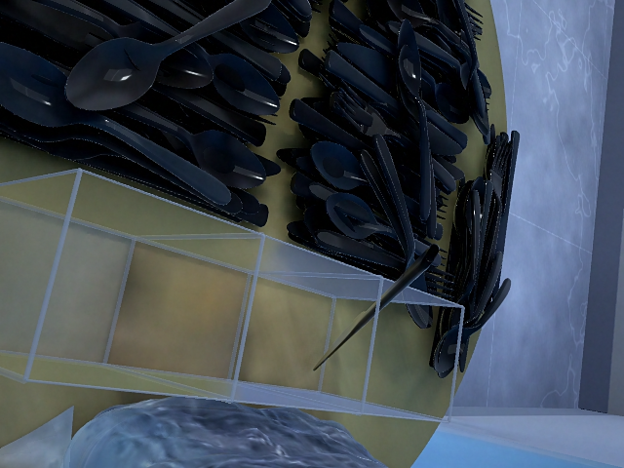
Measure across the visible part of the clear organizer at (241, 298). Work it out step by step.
True size ≈ 6.6 cm
Opposite edges: (217, 400), (234, 224)
Apparent size = sqrt((234 - 217)^2 + (400 - 224)^2) = 177 px
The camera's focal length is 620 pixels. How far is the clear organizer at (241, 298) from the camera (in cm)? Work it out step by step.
Distance from the camera = focal length * true size / apparent size = 620 * 6.6 / 177 = 23.1 cm
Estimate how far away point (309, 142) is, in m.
0.39
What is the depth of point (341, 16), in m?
0.40
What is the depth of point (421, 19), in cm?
45.3
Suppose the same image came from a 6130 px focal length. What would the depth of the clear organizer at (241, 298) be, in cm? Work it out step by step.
Distance from the camera = focal length * true size / apparent size = 6130 * 6.6 / 177 = 228.6 cm
